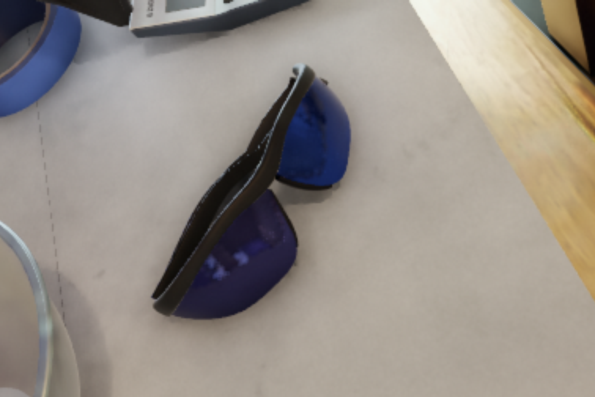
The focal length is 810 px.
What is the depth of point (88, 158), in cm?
46.5
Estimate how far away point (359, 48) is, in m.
0.40
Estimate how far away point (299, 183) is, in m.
0.35
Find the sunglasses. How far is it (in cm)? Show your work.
Pixel: (254, 246)
Edge pixels: (189, 318), (337, 96)
Size in pixels = √((337 − 189)² + (318 − 96)²) = 267 px
Physical size ≈ 12.3 cm
Depth = focal length × physical size / size in pixels = 810 × 12.3 / 267 = 37.3 cm
